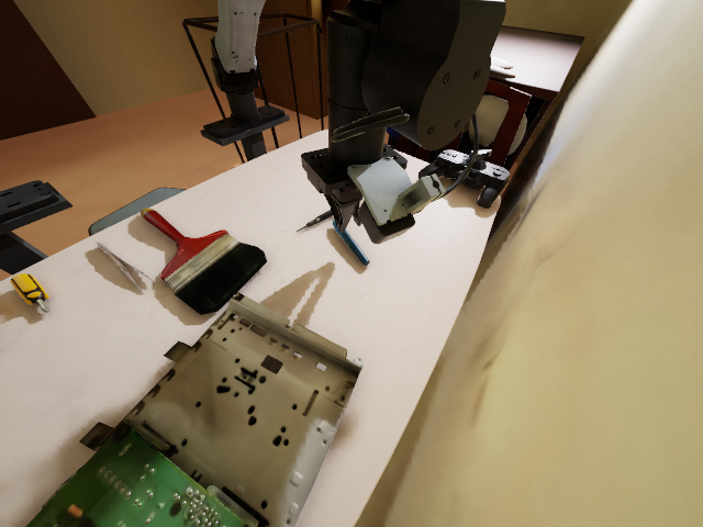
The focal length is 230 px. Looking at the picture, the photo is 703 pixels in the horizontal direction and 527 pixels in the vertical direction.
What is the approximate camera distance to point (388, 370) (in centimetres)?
24.7

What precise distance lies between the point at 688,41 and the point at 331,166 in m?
0.358

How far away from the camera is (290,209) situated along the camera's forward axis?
404 mm

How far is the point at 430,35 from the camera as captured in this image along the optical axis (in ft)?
0.396

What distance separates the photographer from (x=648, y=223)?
0.448ft

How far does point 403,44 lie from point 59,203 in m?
0.545

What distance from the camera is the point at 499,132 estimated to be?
590mm

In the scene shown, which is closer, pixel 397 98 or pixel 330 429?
pixel 397 98

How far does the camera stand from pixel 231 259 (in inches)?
12.21

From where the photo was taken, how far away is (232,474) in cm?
16.9

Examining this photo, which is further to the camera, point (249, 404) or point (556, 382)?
point (249, 404)

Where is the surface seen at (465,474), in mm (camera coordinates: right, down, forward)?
(82, 153, 169)

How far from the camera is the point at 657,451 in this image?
7.6 centimetres

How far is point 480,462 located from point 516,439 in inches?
1.54

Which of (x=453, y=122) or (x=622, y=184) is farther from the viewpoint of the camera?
(x=622, y=184)

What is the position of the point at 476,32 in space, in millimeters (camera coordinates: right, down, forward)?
(62, -116, 117)

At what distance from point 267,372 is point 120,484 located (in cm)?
10.3
